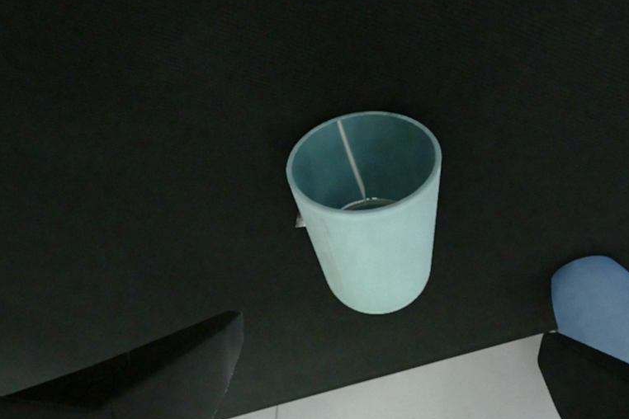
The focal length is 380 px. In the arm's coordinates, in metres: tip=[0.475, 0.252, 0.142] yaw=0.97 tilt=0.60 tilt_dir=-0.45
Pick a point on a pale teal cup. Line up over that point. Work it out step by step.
Pale teal cup: pixel (389, 162)
Spot straight below the gripper: (362, 99)
Offset right in the picture ≈ 0.017 m
Offset up in the picture ≈ -0.035 m
Picture right, in the arm's axes = (cos(yaw), sin(yaw)) = (cos(0.97), sin(0.97)) = (0.565, 0.825)
Picture up, in the arm's axes = (-sin(yaw), cos(yaw)) = (-0.825, 0.565)
Move = offset right * picture right + offset up * picture up = 0.017 * (0.565, 0.825) + (-0.035) * (-0.825, 0.565) = (0.038, -0.006) m
New position = tip + move = (0.475, 0.252) + (0.038, -0.006) = (0.513, 0.246) m
Length of the move = sqrt(0.038^2 + (-0.006)^2) = 0.038 m
Lined up already (within 0.02 m)? 0.038 >= 0.02, so no
